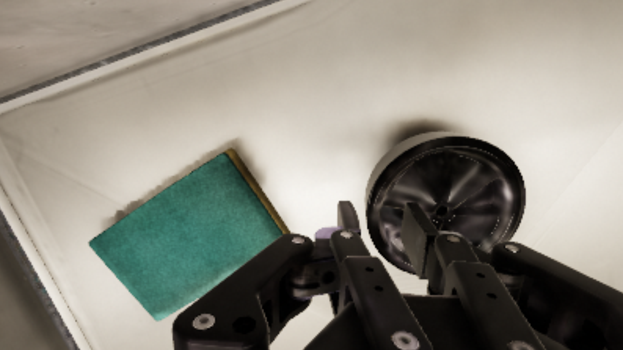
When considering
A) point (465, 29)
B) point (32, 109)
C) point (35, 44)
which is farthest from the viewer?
point (32, 109)

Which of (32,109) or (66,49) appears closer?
(66,49)

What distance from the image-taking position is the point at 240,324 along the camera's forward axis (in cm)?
8.2

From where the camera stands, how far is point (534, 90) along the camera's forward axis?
0.194 m

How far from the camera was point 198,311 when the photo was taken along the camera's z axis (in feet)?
0.272

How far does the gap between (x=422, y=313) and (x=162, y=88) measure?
19.1 cm

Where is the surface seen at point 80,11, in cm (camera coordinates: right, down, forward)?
(-8.7, -6.1, 12.1)

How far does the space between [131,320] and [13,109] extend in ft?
0.564

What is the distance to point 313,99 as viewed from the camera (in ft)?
0.659

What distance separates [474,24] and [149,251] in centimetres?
24.1

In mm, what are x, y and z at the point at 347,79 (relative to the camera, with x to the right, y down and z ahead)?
(21, -57, 196)

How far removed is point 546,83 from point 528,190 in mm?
65

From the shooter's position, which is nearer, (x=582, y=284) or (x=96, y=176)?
(x=582, y=284)

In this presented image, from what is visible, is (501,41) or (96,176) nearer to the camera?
(501,41)

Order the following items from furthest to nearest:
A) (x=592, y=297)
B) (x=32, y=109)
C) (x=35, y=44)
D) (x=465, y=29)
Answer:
1. (x=32, y=109)
2. (x=465, y=29)
3. (x=35, y=44)
4. (x=592, y=297)

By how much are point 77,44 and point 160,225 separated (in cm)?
11.1

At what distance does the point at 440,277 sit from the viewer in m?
0.127

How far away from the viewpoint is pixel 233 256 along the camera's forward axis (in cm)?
21.7

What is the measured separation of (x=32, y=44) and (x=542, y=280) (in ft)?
0.700

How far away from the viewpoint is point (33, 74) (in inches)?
6.90

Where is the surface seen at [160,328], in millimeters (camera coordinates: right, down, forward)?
(-119, 121, 254)

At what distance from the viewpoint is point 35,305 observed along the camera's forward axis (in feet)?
0.765

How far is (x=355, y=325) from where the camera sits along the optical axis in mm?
84
